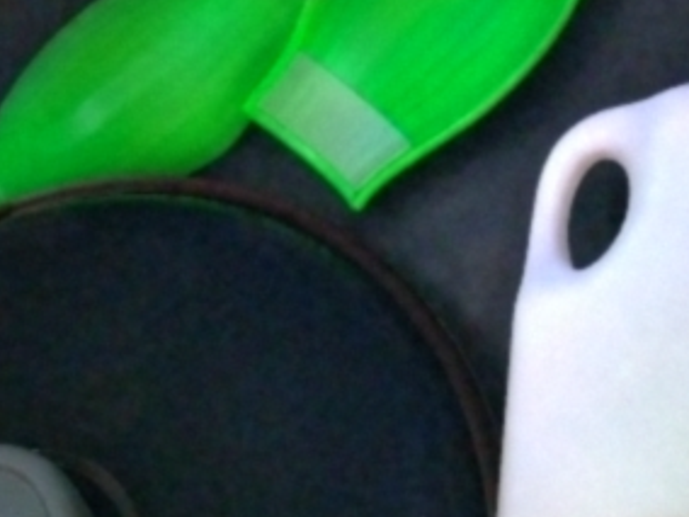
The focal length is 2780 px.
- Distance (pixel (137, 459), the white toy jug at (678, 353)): 7.3 cm
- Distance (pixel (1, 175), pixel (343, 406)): 7.1 cm
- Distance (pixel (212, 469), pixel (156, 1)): 7.4 cm
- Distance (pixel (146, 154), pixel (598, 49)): 6.4 cm
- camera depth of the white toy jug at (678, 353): 32.2 cm
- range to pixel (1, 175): 39.1 cm
